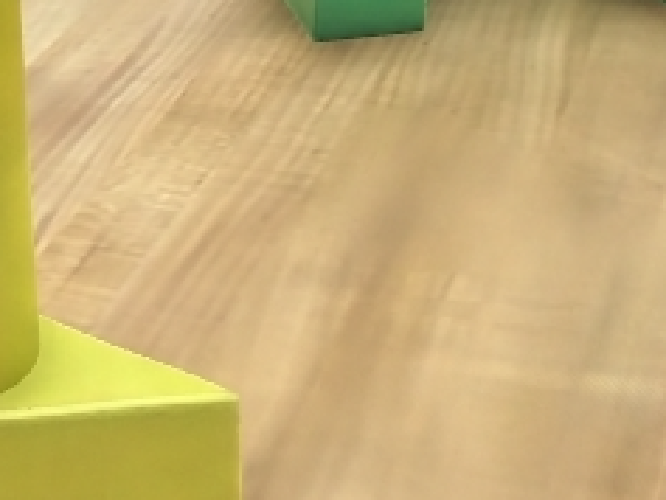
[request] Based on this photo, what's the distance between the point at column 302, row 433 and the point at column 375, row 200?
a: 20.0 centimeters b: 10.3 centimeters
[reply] b
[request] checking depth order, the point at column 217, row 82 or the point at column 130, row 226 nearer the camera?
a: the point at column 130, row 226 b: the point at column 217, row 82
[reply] a
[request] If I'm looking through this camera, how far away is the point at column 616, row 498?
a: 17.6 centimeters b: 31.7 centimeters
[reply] b
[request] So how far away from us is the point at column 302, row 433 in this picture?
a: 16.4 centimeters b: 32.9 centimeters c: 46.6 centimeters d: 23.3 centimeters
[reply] b
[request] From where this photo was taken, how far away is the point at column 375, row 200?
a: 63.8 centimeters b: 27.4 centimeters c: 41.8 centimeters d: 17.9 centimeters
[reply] c
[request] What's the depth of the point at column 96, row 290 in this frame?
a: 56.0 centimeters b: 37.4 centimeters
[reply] b
